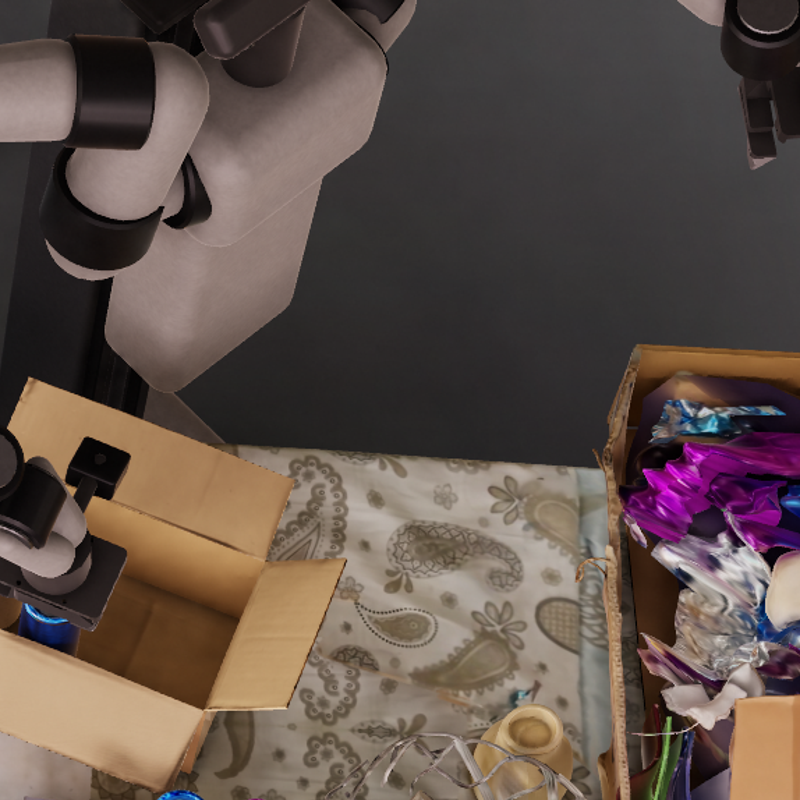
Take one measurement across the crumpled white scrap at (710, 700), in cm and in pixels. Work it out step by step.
Physical size ≈ 7.9 cm
Endpoints: (675, 713), (763, 683)
Size in the image = √((763 - 675)² + (713 - 683)²) = 93 px
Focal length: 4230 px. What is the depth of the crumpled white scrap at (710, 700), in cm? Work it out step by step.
Depth = focal length · physical size / size in the image = 4230 · 7.9 / 93 = 359.3 cm
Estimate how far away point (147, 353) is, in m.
3.707
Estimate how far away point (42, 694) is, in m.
3.505
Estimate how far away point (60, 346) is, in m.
3.913
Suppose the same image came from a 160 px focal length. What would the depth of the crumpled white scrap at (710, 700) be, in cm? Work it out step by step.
Depth = focal length · physical size / size in the image = 160 · 7.9 / 93 = 13.6 cm
